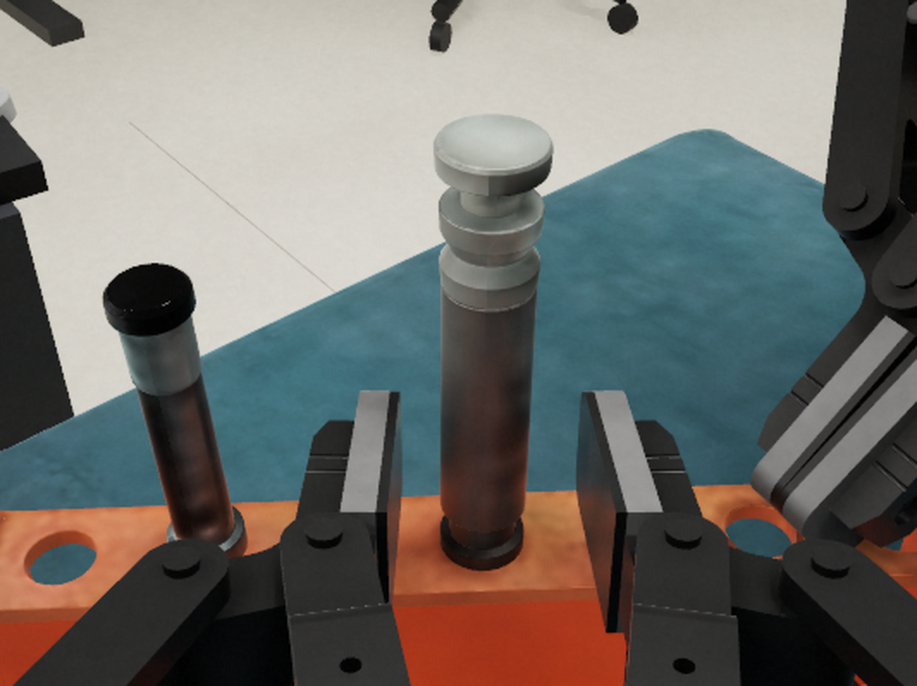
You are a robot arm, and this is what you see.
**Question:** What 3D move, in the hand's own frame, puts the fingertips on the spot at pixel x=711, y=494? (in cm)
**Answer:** 4.3 right, then 2.1 down, then 2.0 forward

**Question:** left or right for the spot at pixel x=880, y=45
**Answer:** right

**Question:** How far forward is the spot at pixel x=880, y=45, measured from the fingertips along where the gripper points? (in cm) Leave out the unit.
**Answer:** 5.3

